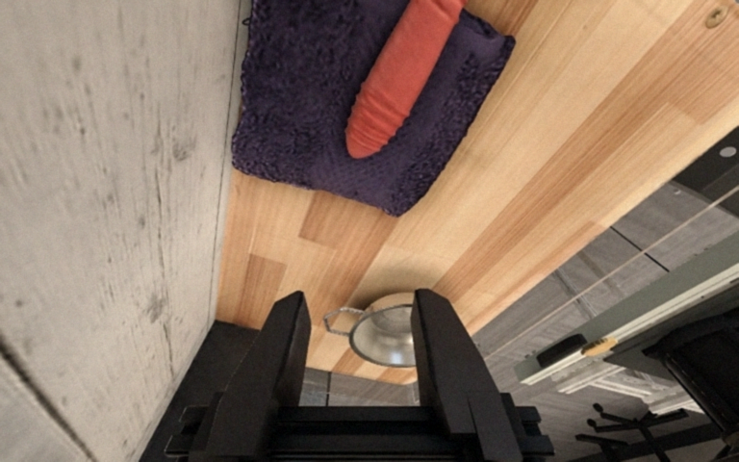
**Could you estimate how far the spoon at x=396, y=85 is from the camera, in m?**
0.107

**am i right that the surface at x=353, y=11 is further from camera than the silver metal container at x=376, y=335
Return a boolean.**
False

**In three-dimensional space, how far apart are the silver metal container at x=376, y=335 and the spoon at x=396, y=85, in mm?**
217

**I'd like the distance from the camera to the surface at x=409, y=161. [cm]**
14.2

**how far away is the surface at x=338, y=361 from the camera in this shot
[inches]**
12.0

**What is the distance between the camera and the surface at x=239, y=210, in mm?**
174

